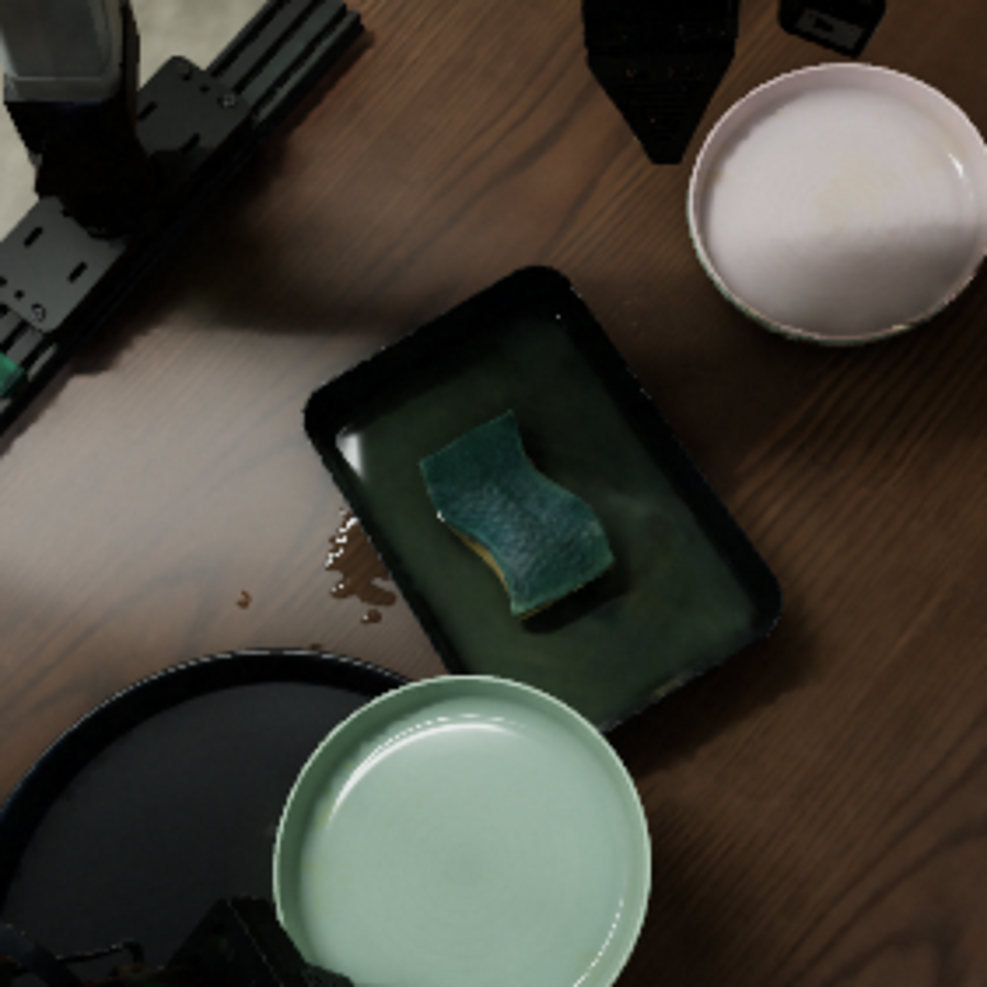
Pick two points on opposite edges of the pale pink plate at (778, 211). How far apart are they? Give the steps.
Real span ≈ 17.9 cm
Edges: (843, 63), (843, 339)
Span in pixels = 339 − 63 = 276 px
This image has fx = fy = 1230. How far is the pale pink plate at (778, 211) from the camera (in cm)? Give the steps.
Distance from the camera = focal length × real span ÷ span in pixels = 1230 × 17.9 ÷ 276 = 79.8 cm
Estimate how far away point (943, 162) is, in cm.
77.2
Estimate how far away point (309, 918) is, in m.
0.611
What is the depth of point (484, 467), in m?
0.731
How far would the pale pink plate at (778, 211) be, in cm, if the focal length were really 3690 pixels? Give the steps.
Distance from the camera = focal length × real span ÷ span in pixels = 3690 × 17.9 ÷ 276 = 239.3 cm
